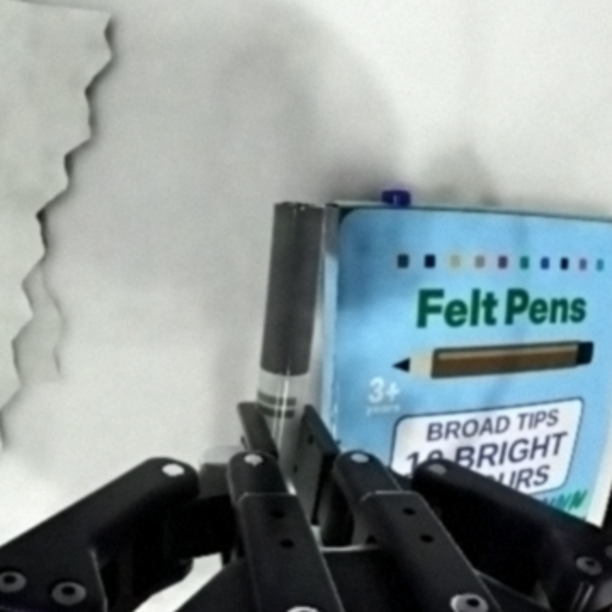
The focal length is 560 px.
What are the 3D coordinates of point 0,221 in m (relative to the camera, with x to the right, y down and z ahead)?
(-0.115, -0.034, 0.188)

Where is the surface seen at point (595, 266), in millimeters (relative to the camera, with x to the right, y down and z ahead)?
(137, -20, 239)

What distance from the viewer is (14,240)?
0.191 metres

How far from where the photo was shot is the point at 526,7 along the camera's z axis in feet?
0.745

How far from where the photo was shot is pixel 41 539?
80mm

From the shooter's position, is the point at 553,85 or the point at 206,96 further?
the point at 553,85

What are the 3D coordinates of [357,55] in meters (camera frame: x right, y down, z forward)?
(0.025, -0.102, 0.213)

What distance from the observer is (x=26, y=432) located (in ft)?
0.690

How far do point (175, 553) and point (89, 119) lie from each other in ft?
0.527

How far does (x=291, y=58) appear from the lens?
20.8 centimetres

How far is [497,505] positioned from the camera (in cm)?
11.3

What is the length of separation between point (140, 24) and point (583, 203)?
8.51 inches

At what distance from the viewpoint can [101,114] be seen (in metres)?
0.194

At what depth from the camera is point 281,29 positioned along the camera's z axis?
20.4cm

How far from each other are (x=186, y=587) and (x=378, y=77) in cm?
24.9

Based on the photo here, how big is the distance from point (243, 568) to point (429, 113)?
0.649 ft

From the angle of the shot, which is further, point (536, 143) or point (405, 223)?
point (536, 143)

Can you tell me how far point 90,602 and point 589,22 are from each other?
308mm

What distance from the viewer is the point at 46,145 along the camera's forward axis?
0.615 feet

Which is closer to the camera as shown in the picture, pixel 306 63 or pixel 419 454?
pixel 306 63

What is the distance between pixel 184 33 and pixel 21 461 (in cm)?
19.3
